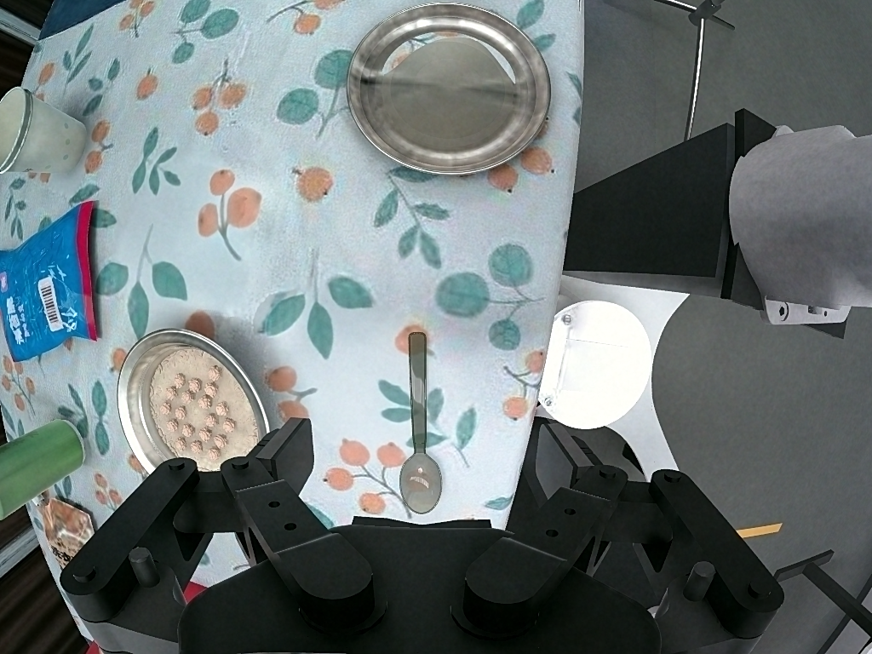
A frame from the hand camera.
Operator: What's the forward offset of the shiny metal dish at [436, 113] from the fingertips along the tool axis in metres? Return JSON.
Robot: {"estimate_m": 0.124}
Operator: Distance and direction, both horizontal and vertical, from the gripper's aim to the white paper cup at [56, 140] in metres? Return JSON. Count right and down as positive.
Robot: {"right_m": -0.309, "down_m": -0.189}
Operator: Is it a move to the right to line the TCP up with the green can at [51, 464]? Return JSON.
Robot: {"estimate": false}
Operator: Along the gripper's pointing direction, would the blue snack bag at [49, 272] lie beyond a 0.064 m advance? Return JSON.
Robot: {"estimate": true}
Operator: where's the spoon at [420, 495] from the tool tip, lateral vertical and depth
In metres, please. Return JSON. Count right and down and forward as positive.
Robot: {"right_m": -0.006, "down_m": 0.101, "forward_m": 0.118}
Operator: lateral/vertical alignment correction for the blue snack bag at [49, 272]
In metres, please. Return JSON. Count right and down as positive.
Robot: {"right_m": -0.329, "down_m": -0.077}
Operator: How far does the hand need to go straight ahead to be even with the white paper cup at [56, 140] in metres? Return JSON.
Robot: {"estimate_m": 0.081}
